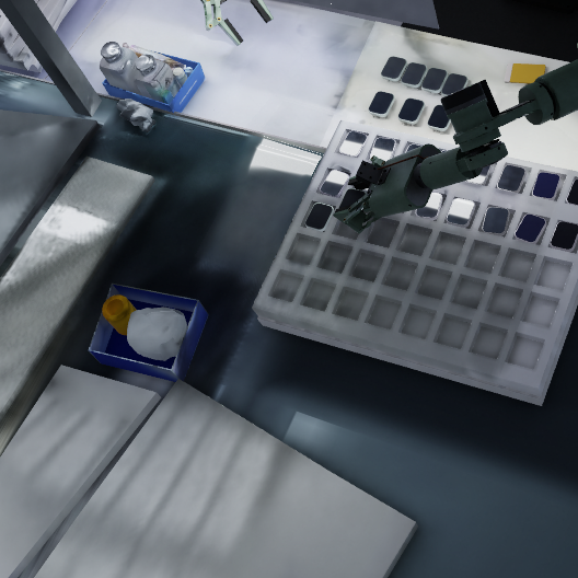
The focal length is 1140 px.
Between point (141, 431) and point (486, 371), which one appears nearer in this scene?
point (486, 371)

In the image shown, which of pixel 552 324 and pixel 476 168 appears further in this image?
pixel 552 324

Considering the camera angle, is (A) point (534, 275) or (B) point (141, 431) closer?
(A) point (534, 275)

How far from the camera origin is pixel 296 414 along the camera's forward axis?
1767mm

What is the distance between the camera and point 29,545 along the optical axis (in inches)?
69.16

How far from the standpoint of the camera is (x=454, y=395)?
67.39 inches

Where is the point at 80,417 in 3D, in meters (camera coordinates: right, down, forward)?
(-0.334, 0.206, 1.837)

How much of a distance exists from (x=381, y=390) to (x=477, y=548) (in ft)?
0.933

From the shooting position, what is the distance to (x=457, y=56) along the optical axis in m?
2.017

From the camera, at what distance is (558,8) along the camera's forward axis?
2.462 meters

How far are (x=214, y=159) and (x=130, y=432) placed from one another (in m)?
0.520

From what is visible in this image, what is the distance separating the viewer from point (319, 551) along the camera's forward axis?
1.633m

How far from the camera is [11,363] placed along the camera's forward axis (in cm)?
193.0

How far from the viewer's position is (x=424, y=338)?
5.581 ft

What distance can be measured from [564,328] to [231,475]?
539mm

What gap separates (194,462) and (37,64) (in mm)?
934

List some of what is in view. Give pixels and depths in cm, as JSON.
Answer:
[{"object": "flat pale panel", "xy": [58, 424], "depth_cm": 184.2}, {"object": "long flat panel", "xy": [73, 258], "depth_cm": 199.6}, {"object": "tray", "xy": [374, 285], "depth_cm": 175.4}]

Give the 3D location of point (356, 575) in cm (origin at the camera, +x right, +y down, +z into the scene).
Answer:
(9.4, 40.1, 160.3)
